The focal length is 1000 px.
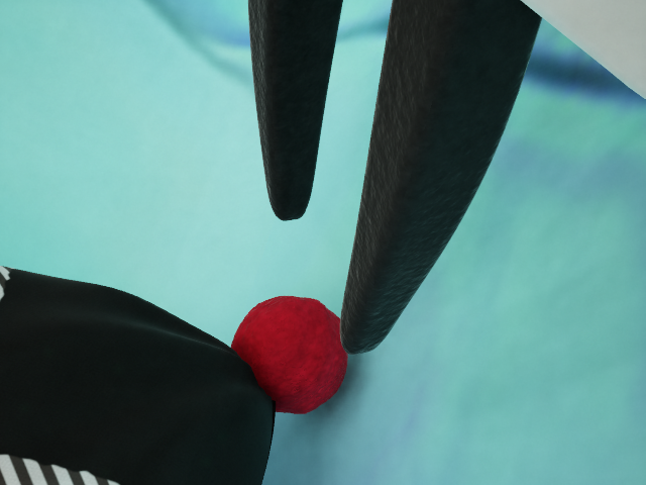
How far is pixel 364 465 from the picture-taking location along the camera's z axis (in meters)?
0.250

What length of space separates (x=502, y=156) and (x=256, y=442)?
99 mm

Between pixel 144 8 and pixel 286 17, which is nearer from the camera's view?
pixel 286 17

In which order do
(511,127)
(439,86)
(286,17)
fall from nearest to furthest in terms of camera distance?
(439,86), (286,17), (511,127)

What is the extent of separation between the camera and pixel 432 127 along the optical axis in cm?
16.6

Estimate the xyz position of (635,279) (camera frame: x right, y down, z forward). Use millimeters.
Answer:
(64, 8, 205)

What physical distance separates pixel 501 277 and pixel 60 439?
0.356 ft

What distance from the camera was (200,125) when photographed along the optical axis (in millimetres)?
409

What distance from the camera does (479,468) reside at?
0.215m

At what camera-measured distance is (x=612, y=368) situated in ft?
0.650

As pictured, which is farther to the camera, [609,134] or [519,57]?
[609,134]

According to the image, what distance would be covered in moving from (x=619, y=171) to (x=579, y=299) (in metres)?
0.032

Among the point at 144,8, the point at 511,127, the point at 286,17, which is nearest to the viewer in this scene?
the point at 286,17

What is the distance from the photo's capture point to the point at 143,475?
0.203 metres

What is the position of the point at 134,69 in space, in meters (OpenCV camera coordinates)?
(-0.078, -0.072, 0.414)

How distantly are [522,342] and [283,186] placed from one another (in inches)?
2.72

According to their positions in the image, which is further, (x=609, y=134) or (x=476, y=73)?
(x=609, y=134)

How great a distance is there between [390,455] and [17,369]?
91 mm

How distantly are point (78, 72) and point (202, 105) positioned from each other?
0.052m

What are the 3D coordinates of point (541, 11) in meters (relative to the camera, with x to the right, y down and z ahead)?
(0.026, -0.028, 0.121)

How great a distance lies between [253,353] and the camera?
0.258m

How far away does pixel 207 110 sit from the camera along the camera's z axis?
0.413 m

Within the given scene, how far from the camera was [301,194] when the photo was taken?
25.0 centimetres
